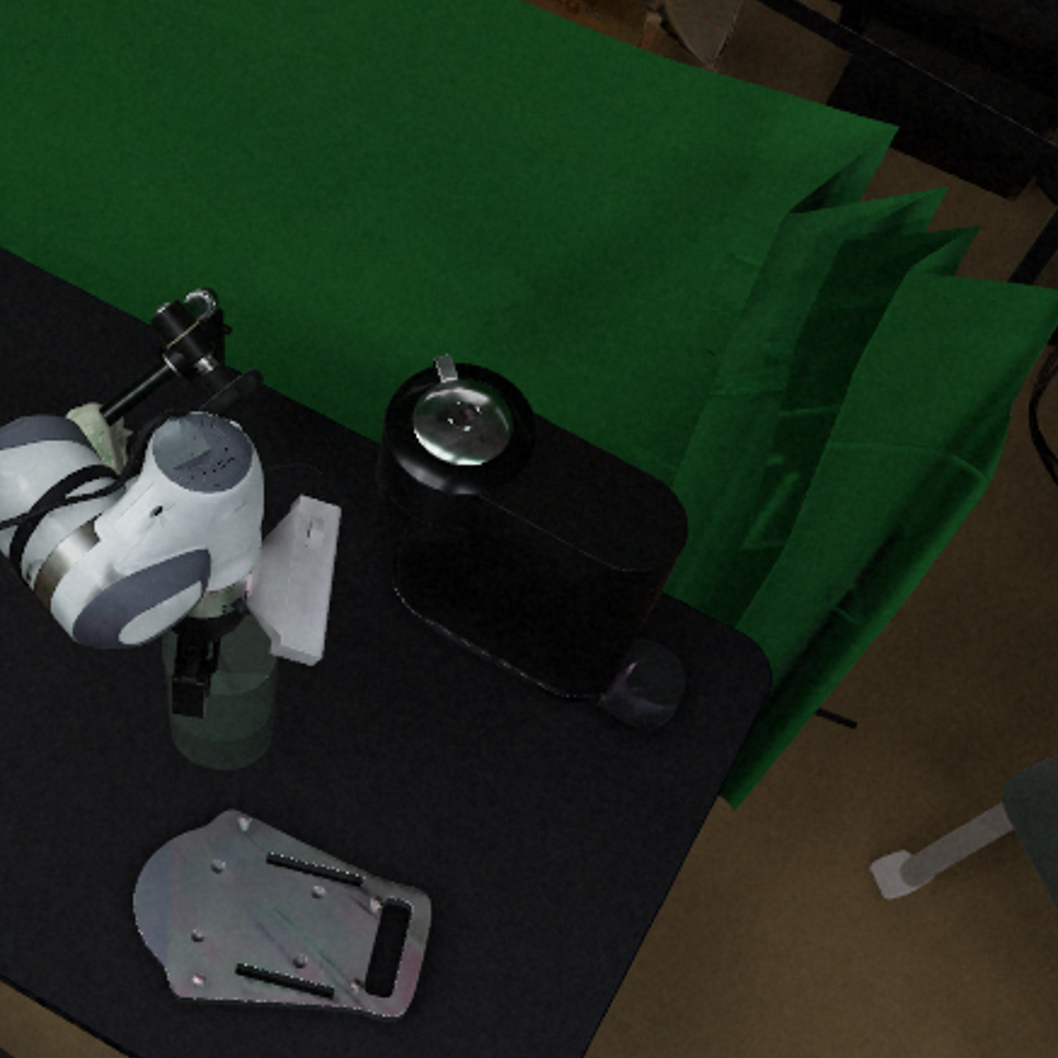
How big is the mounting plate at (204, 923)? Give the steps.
Real size: about 28.4 cm
Opposite edges: (133, 898), (430, 926)
Apparent size = sqrt((430 - 133)^2 + (926 - 898)^2) = 298 px
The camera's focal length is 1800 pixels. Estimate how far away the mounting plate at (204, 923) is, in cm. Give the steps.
Distance from the camera = focal length * real size / apparent size = 1800 * 28.4 / 298 = 171.5 cm
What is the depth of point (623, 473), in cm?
161.6
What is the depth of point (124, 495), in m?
1.234
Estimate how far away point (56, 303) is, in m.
2.006
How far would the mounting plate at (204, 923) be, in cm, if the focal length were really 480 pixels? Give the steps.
Distance from the camera = focal length * real size / apparent size = 480 * 28.4 / 298 = 45.7 cm
